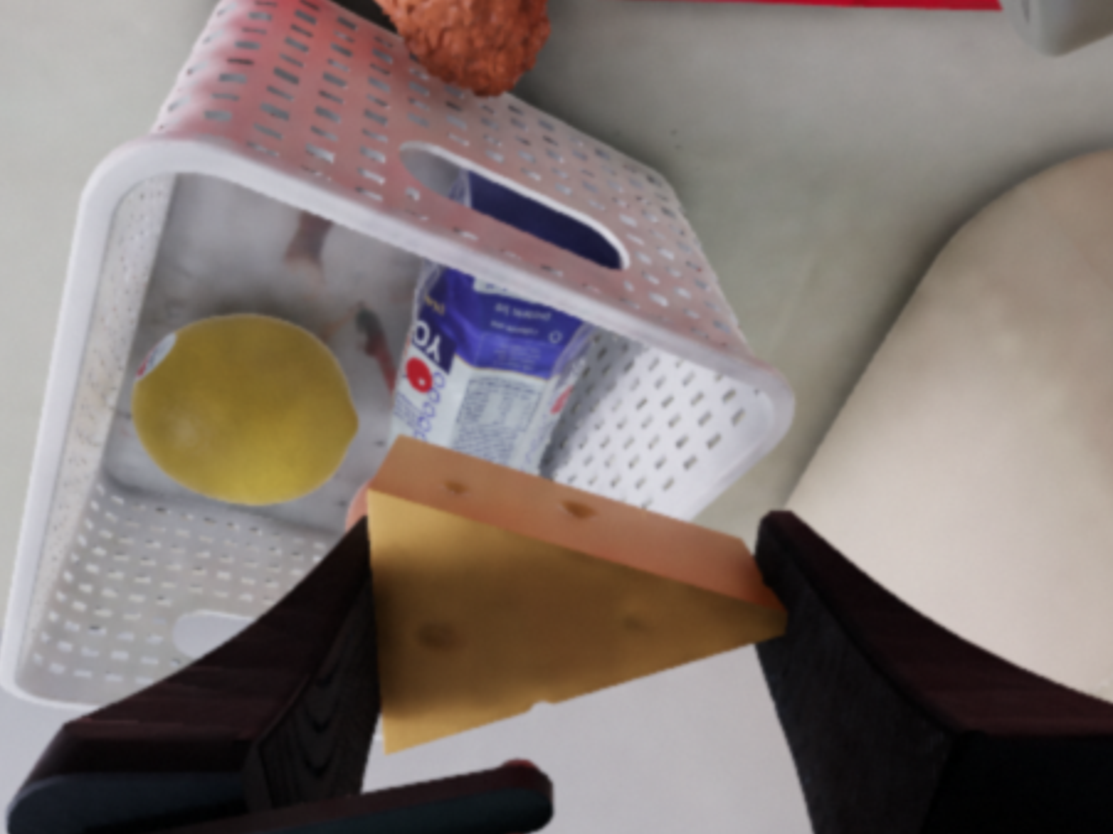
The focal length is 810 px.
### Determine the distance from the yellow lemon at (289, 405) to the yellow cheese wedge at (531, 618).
Estimated: 4.8 inches.

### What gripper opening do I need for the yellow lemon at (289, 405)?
About 2.3 inches, judging by the image.

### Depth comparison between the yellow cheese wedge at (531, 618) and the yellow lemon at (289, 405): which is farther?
The yellow lemon, by depth.

